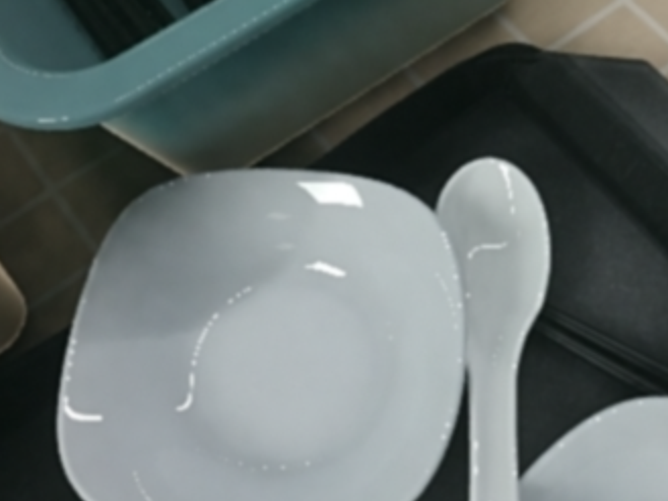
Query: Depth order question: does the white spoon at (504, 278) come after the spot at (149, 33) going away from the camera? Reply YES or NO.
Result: NO
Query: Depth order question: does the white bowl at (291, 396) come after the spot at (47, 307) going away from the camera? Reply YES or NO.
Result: NO
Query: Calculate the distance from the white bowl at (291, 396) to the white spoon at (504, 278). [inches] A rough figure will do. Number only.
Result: 3
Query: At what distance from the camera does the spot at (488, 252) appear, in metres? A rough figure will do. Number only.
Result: 0.23
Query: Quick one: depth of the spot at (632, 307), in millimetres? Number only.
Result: 213
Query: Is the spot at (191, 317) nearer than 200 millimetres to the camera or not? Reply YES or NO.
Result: NO
